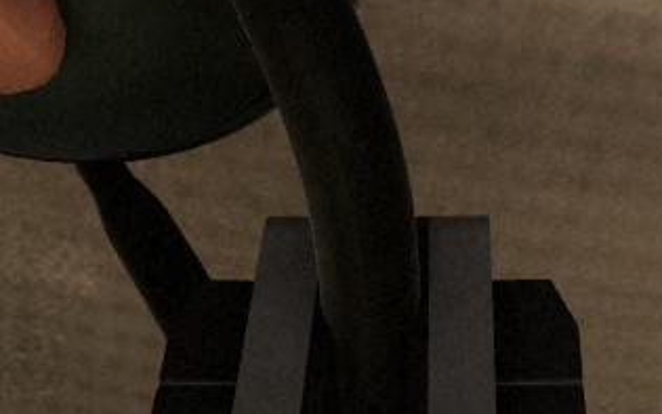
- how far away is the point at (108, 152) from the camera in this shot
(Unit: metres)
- Maybe 0.192 m.
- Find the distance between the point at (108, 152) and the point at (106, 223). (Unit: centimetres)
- They're about 0.9 cm apart.
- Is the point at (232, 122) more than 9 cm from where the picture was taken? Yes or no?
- yes
